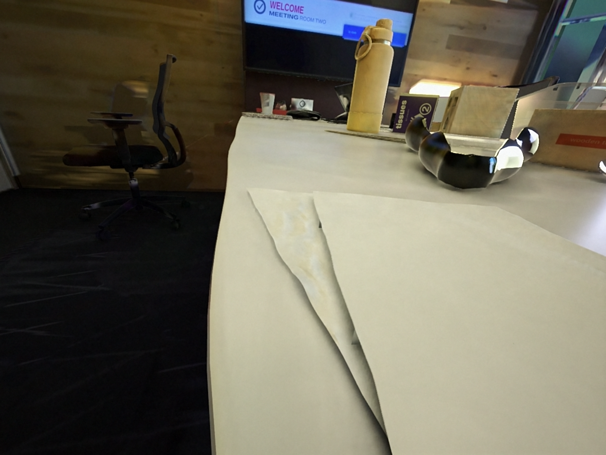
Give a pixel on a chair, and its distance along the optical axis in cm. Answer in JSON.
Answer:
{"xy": [86, 158], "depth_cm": 131.4}

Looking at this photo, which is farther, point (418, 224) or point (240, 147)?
point (240, 147)

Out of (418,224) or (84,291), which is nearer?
(418,224)

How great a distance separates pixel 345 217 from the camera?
7.9 centimetres

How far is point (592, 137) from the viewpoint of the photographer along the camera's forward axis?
0.873 ft

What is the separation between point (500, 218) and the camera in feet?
0.31

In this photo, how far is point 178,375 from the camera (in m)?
0.77

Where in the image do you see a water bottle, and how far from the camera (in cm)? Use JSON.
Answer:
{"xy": [378, 68], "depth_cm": 60.6}

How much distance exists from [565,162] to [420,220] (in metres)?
0.35

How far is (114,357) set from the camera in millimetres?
809

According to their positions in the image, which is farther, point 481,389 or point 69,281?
point 69,281

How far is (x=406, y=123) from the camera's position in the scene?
2.488 ft

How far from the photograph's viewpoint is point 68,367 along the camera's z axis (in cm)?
77.0

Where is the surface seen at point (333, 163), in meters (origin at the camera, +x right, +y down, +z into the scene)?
(0.025, -0.052, 0.198)

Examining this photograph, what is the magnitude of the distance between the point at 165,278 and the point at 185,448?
0.76 metres

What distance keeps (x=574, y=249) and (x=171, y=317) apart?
1151 mm

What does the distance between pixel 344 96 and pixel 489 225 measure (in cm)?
141.3

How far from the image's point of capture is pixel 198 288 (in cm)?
114.3

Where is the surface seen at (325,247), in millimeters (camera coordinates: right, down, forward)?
(6, 6, 66)
